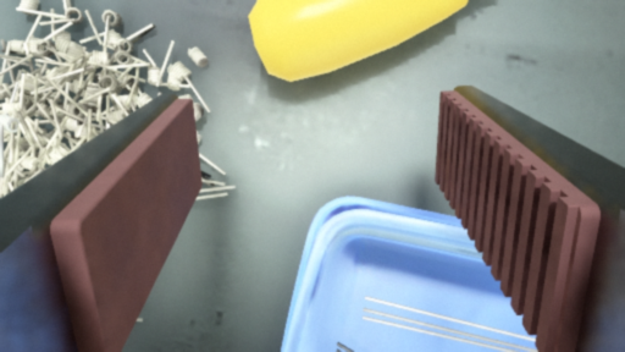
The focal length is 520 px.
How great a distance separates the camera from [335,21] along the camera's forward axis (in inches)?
5.12

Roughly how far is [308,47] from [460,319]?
0.269 feet

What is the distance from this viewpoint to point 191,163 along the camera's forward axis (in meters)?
0.10

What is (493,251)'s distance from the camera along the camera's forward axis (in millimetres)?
76

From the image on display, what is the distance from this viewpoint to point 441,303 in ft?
0.47

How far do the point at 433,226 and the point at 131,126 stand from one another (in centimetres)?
6.1

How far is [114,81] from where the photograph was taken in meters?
0.15

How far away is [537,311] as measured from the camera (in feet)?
0.20

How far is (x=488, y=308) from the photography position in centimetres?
14.1

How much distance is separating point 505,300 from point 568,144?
0.08 meters

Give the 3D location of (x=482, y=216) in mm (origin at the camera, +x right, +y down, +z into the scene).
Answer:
(26, 6, 80)

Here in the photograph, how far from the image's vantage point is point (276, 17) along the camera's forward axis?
13.0cm

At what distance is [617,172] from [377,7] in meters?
0.09

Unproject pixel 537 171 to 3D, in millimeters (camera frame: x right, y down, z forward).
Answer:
(27, -1, 62)

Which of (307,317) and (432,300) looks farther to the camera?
(432,300)

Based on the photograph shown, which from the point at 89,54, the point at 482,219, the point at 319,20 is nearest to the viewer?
the point at 482,219

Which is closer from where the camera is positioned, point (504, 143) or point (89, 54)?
point (504, 143)
